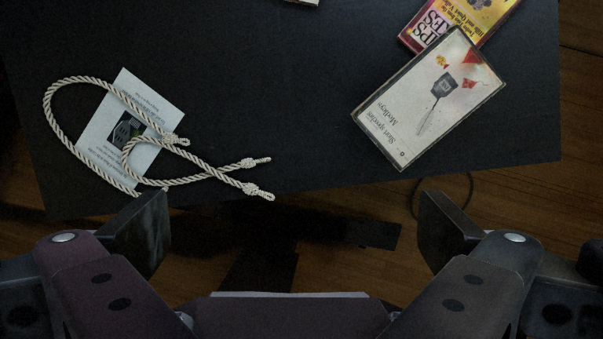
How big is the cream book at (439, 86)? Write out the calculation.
Real size ~ 17.7 cm
Edge pixels: (373, 142), (481, 52)
Size in pixels = sqrt((481 - 373)**2 + (142 - 52)**2) = 141 px
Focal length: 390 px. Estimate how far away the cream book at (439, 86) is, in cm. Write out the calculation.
Depth = focal length * real size / size in pixels = 390 * 17.7 / 141 = 49.0 cm
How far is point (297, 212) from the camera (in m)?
1.06
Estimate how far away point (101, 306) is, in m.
0.06
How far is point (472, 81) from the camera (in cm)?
50.4
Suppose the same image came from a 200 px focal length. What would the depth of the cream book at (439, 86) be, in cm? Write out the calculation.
Depth = focal length * real size / size in pixels = 200 * 17.7 / 141 = 25.1 cm
